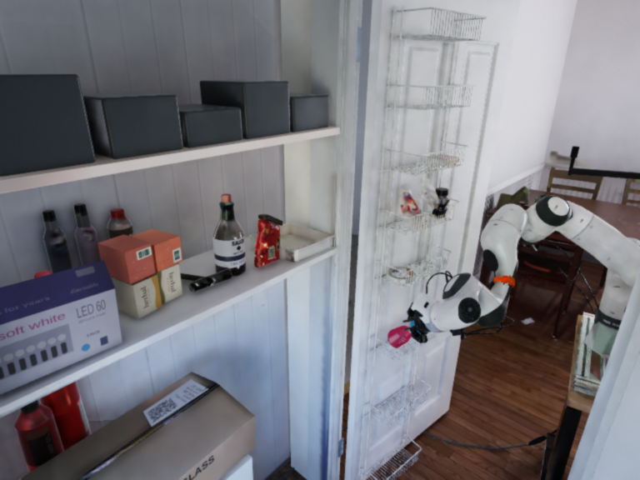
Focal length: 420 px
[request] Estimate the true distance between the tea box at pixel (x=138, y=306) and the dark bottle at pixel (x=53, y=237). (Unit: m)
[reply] It comes to 0.24 m.
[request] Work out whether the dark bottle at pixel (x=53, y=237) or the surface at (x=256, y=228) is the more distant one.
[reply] The surface at (x=256, y=228) is the farther one.
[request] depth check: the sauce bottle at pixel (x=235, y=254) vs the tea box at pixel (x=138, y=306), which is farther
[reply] That's the sauce bottle.
